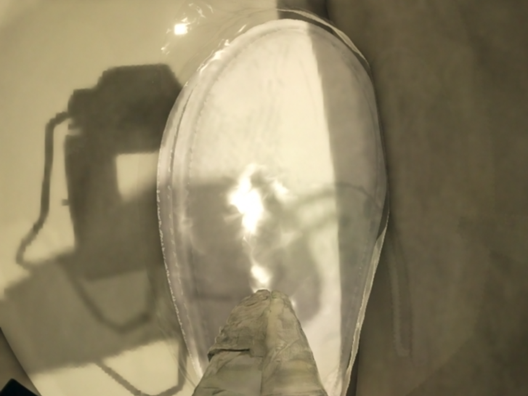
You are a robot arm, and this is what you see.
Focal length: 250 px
My fingers vs the surface at column 107, row 141: how far apart, left to right, in mm? 82 left
How far laterally do the gripper fingers have to travel to be aligned with the surface at column 61, row 170, in mm? 108 left
In this image, is the surface at column 376, row 393 less than 70 millimeters from the tips of the fingers? Return a boolean. False
